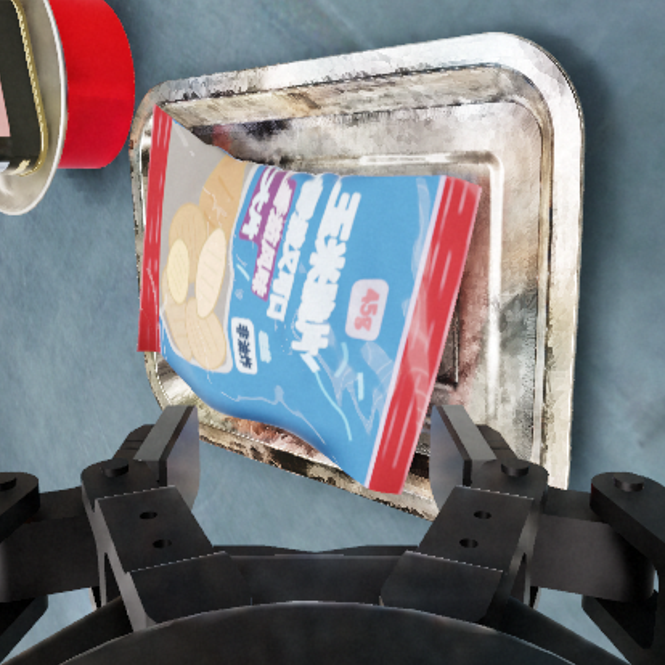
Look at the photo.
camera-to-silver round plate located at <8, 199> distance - 44.2 centimeters
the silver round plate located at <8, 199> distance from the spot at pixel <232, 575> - 41.1 centimeters
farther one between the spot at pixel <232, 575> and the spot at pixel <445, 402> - the spot at pixel <445, 402>
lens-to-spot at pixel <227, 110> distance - 36.2 centimeters
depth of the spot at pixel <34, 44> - 40.2 centimeters
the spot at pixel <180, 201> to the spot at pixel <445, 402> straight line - 16.3 centimeters
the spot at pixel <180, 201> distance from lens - 37.0 centimeters
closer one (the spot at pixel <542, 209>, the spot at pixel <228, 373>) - the spot at pixel <542, 209>
